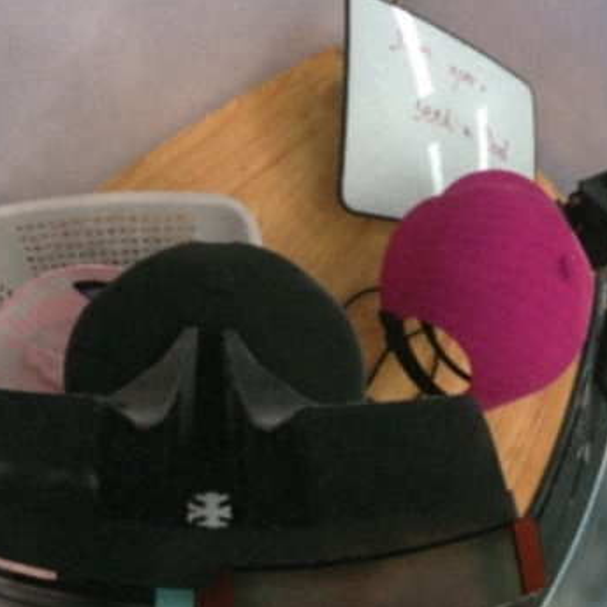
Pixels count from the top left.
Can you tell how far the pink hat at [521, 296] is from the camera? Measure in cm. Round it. 21 cm
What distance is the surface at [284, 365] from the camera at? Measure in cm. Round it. 15 cm
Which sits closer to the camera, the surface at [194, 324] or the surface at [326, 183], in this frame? The surface at [194, 324]
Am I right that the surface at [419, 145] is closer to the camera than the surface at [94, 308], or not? No
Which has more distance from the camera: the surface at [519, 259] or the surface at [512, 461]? The surface at [512, 461]
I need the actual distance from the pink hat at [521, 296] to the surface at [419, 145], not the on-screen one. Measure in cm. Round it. 32 cm
